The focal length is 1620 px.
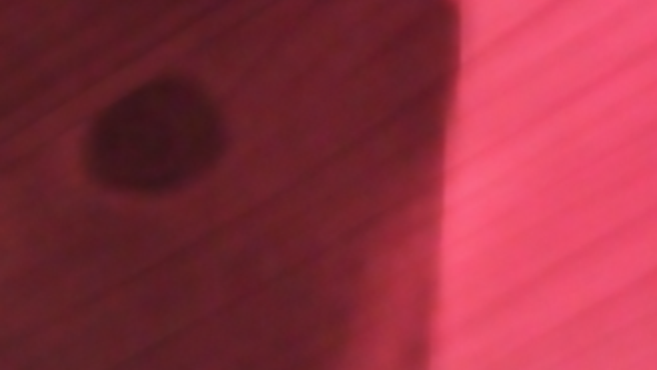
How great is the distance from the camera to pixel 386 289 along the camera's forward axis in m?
0.162

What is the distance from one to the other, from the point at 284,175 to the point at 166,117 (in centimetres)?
1.3

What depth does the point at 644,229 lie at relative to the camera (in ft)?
0.525

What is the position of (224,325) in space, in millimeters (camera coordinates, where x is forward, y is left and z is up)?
(164, 10, -14)

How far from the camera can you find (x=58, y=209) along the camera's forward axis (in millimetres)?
158

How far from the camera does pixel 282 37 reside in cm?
15.2

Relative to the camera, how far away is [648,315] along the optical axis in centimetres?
16.4

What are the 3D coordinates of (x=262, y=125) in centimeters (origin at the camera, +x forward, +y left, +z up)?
(15.5, 0.6, 0.6)

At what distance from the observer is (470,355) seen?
165 millimetres

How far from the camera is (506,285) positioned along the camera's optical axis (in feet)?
0.532

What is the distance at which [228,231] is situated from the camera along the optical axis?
16.0cm

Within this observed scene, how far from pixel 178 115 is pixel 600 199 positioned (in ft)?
0.135

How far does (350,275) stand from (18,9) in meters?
0.042

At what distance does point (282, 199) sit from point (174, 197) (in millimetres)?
11

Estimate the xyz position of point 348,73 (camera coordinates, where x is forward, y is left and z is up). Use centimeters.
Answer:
(15.3, -0.2, 1.0)

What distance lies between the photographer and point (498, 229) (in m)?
0.160
